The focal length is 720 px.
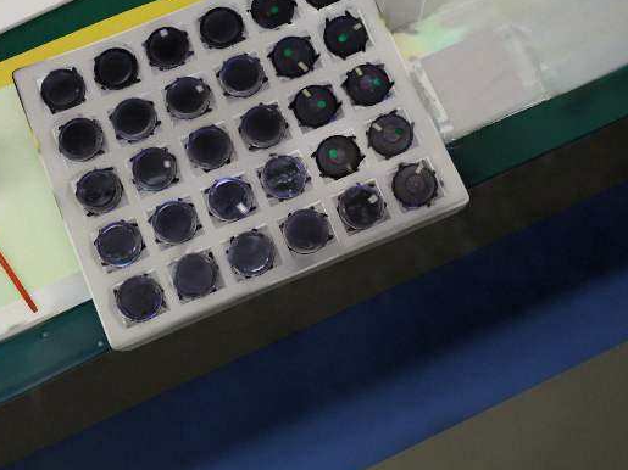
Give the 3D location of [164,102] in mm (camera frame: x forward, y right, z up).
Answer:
(817, -171, 151)

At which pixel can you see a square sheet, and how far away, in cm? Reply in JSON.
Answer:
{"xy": [470, 82], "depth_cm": 86.5}

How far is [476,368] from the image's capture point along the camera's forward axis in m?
1.542

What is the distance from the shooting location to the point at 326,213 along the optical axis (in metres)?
0.800

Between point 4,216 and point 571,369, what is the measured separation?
46.97 inches

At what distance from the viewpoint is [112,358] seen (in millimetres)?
1563

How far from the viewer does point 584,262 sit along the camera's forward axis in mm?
1578

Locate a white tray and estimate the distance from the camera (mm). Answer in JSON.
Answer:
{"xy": [267, 217], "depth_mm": 792}

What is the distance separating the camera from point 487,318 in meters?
1.561

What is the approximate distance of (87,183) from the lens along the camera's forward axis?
31.45 inches

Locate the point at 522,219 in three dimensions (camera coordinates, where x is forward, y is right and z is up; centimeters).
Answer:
(160.0, 46.7, 3.4)

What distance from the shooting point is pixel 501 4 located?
0.887 metres

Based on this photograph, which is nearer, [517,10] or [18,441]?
[517,10]

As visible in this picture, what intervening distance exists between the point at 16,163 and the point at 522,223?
1107mm

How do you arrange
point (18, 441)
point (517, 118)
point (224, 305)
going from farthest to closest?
point (18, 441), point (517, 118), point (224, 305)

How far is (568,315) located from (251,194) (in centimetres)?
101.1

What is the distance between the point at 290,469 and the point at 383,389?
259 mm

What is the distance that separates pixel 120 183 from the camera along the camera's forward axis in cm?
80.0

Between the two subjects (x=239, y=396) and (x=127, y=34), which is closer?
(x=127, y=34)
